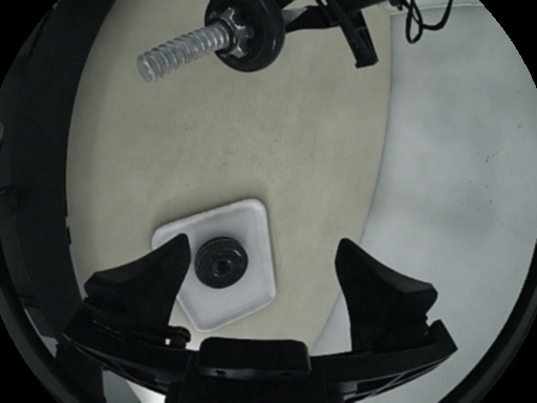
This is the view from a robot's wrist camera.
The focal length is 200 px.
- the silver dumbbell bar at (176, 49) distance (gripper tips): 6 inches
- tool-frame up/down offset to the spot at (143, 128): up by 3 inches
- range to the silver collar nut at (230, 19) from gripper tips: 7 inches
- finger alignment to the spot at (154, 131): left by 6 inches, up by 3 inches
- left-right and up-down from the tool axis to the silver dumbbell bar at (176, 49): left by 2 inches, up by 5 inches
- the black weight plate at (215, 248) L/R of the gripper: left
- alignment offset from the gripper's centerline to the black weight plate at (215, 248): left by 3 inches, down by 4 inches
